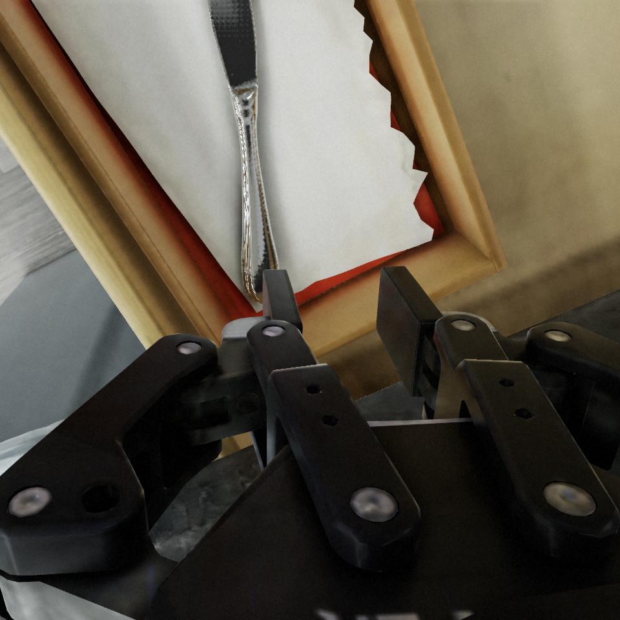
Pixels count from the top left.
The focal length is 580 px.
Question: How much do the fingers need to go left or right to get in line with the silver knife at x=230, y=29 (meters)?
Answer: About 0.028 m left.

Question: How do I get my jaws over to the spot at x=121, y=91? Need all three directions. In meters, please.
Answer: 0.082 m left, 0.046 m up and 0.148 m forward, relative to the hand.

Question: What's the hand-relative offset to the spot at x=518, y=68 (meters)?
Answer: Go 0.124 m right, 0.055 m up and 0.167 m forward.

